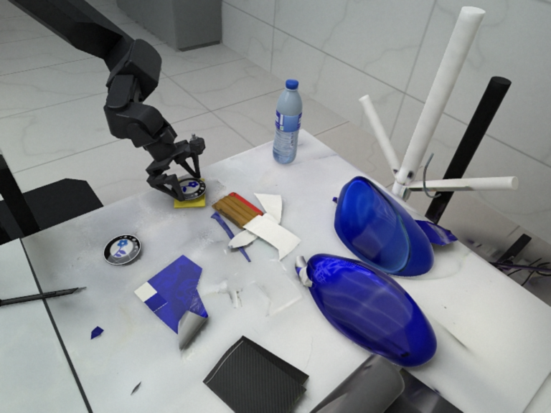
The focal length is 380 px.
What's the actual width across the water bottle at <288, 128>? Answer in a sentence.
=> Measured across, the water bottle at <288, 128> comes to 2.5in.
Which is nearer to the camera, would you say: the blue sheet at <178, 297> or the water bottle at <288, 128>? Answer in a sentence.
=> Between the blue sheet and the water bottle at <288, 128>, the one closer to the camera is the blue sheet.
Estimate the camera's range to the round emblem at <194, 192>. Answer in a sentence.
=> Seen from the camera, the round emblem at <194, 192> lies at a depth of 34.9in.
